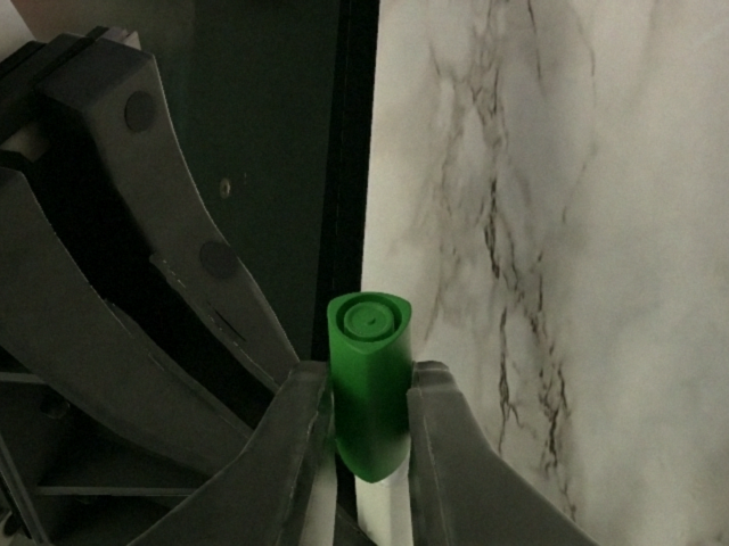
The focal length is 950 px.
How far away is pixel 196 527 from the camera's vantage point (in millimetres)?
87

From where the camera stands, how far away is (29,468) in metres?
0.197

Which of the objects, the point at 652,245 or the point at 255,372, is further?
the point at 652,245

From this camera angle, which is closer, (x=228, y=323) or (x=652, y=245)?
(x=228, y=323)

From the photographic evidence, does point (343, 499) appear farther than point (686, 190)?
No

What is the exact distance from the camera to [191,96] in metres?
0.463

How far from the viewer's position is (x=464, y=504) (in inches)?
3.62

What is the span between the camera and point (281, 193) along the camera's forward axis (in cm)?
39.4

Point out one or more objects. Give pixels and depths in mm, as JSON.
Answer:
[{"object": "green pen cap", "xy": [369, 362], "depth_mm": 129}]

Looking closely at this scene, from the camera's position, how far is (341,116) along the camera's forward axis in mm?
366

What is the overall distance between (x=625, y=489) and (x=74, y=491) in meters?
0.143

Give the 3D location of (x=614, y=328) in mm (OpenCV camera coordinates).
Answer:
(68, 15, 258)

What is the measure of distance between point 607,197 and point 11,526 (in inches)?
6.75

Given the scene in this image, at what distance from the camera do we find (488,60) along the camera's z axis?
296 millimetres

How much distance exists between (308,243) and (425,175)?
74 mm

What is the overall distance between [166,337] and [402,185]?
14.6 cm

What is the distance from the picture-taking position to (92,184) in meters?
0.185

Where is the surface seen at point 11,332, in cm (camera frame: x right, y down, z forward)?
(-6.1, 1.0, 16.2)
